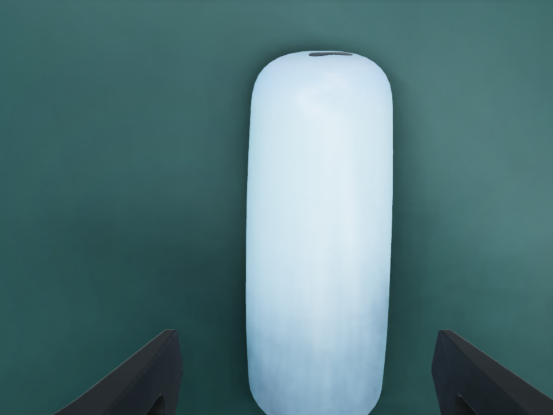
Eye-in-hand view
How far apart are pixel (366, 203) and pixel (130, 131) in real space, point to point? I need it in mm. The estimated distance from pixel (130, 131) to pixel (366, 203) is 65 mm.
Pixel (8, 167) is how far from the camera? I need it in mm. Pixel (8, 167) appears at a camera distance of 112 mm.
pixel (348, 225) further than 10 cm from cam no
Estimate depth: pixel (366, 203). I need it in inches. Measured from the camera, pixel (366, 203) is 3.4 in away.
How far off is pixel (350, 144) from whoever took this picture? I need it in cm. The depth of pixel (350, 144) is 8.0 cm.
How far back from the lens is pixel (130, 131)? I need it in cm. In camera coordinates, pixel (130, 131) has a depth of 10.9 cm.
